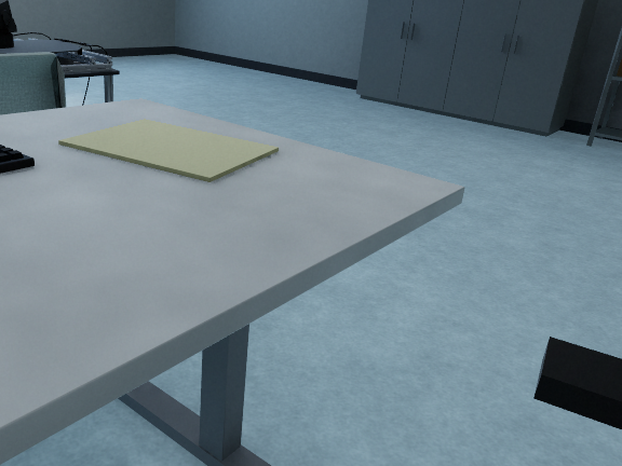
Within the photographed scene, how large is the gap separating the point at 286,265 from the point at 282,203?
0.585 feet

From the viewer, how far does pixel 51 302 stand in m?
0.47

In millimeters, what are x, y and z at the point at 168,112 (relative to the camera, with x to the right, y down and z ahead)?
(-287, -244, 1161)

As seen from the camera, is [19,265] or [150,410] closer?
[19,265]

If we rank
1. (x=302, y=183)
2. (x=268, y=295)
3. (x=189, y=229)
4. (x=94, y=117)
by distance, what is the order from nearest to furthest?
(x=268, y=295) < (x=189, y=229) < (x=302, y=183) < (x=94, y=117)

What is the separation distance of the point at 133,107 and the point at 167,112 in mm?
80

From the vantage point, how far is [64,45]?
165.9 centimetres

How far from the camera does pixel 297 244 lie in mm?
632

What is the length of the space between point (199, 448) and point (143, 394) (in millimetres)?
225

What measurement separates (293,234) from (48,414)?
34.6cm

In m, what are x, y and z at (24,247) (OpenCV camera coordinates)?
(-0.283, 0.014, 0.556)

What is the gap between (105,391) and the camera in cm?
40.1

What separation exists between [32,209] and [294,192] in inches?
12.93

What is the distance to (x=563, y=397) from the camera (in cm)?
50.0

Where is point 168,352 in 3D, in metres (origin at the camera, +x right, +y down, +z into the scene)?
(-0.110, 0.092, 0.445)

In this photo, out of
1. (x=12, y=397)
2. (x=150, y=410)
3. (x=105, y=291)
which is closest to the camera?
(x=12, y=397)

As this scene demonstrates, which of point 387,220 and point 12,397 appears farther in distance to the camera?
point 387,220

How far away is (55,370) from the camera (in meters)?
0.39

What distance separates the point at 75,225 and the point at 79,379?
0.27 m

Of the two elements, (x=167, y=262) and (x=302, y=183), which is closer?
(x=167, y=262)

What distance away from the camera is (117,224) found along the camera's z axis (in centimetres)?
62.9

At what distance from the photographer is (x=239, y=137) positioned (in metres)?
1.03

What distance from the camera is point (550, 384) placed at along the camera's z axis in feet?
1.64
